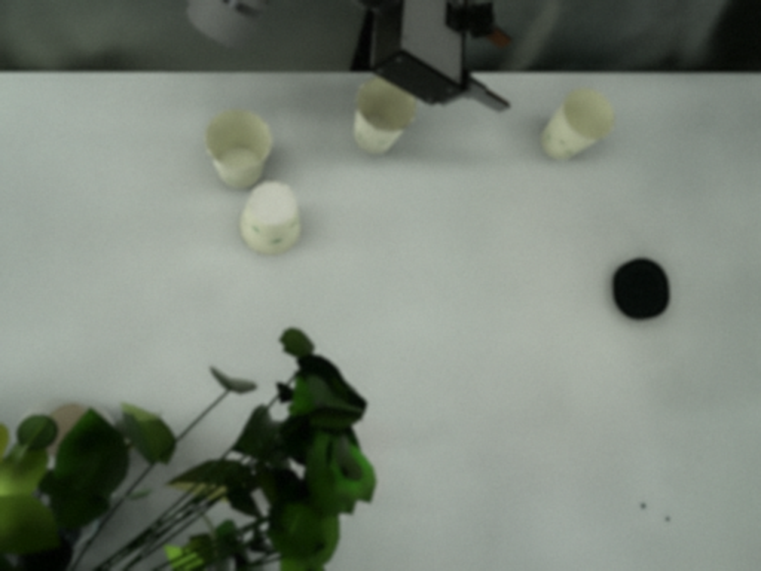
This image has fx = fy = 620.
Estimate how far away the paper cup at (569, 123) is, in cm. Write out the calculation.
Real span ≈ 9.9 cm
Endpoints: (541, 139), (609, 102)
Span in pixels = √((609 − 541)² + (139 − 102)²) = 77 px
Depth = focal length × real span / span in pixels = 620 × 9.9 / 77 = 79.7 cm
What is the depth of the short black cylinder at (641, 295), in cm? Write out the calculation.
Real span ≈ 8.5 cm
Endpoints: (641, 257), (641, 320)
Span in pixels = 320 − 257 = 63 px
Depth = focal length × real span / span in pixels = 620 × 8.5 / 63 = 83.7 cm
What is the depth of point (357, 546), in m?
0.696
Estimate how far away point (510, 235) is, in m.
0.823
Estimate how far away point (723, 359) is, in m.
0.845
